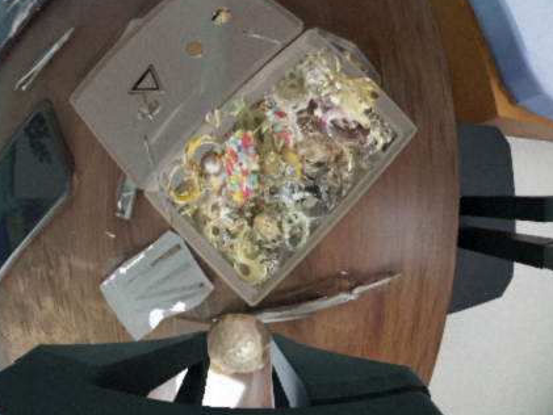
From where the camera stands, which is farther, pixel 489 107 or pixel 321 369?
pixel 489 107

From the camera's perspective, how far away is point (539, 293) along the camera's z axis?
39.06 inches

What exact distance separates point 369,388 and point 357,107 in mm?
137

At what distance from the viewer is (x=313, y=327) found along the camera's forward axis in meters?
0.164

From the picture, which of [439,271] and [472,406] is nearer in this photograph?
[439,271]

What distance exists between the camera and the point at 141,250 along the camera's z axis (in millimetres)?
159

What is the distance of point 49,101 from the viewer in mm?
152

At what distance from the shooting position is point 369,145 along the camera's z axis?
0.148 meters

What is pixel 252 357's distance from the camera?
97 millimetres

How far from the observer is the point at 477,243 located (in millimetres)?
583

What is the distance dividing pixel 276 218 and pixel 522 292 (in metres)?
1.603

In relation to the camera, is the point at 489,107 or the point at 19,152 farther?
the point at 489,107

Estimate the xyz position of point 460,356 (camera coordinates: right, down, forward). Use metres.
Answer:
(0.897, 0.703, 0.974)

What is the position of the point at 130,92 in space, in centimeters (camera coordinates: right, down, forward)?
(-8.7, -7.0, 13.9)

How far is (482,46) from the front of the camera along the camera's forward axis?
657mm

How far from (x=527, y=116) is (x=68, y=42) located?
122.8cm

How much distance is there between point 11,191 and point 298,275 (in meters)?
0.231
